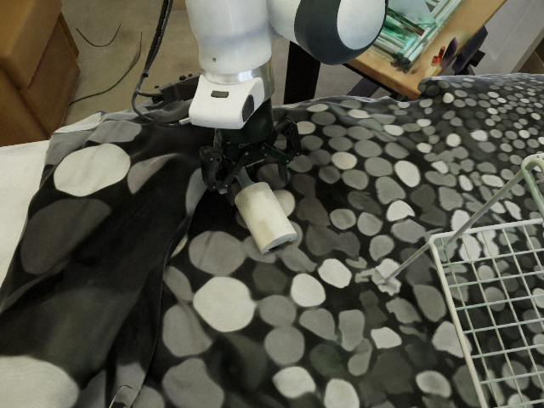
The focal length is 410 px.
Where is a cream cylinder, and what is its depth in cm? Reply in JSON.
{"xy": [261, 212], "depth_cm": 62.7}
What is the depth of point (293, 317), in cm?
59.1
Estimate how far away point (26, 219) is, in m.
0.581
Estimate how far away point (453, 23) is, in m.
0.975
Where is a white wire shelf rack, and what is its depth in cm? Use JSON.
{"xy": [530, 162], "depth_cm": 31.3}
